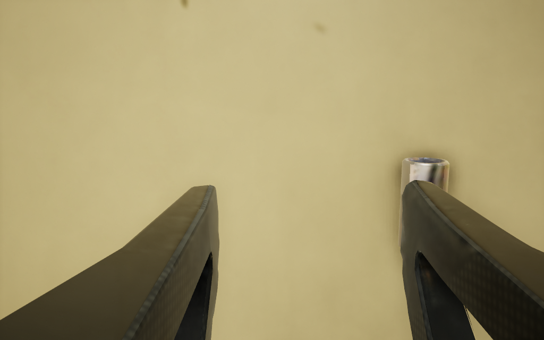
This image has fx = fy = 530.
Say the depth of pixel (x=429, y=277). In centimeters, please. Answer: Looks like 9.9 centimeters.
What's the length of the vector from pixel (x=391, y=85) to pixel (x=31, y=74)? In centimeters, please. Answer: Roughly 11.2 centimeters.
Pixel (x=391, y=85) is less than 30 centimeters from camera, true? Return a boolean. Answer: true
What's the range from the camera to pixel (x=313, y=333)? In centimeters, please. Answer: I'd say 16.6 centimeters.
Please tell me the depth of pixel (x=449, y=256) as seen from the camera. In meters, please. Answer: That's 0.082 meters.
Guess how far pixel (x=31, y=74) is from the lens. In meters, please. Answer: 0.168 meters, roughly.
